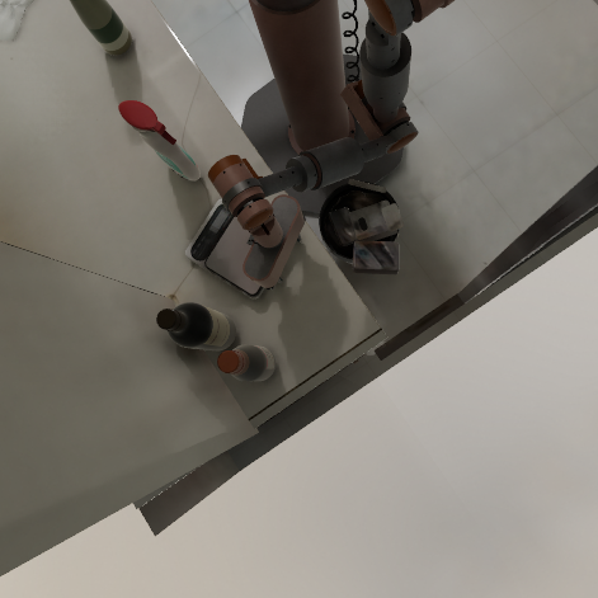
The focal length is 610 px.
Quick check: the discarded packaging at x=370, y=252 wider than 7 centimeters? Yes.
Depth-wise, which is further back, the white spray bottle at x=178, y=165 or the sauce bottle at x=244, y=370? white spray bottle
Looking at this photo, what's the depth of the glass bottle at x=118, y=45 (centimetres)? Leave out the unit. 121.7
